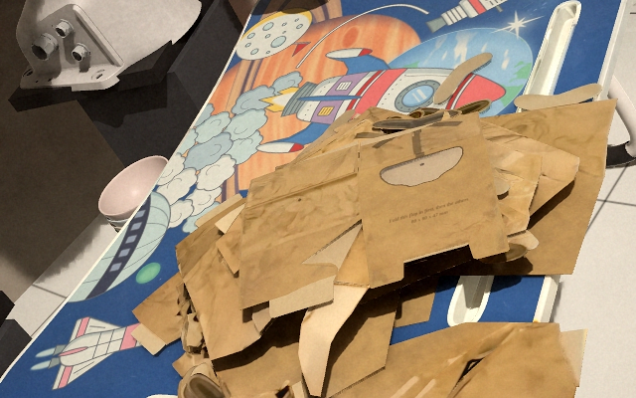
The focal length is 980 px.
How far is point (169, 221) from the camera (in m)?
0.777
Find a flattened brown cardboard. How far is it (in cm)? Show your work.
Location: (413, 180)
Endpoints: (239, 243), (491, 172)
Span in pixels = √((491 − 239)² + (243 − 172)²) = 262 px
Physical span ≈ 16.2 cm
Depth = focal length × physical span / span in pixels = 980 × 16.2 / 262 = 60.6 cm
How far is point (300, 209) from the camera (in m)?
0.614
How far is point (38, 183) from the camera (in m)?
1.303
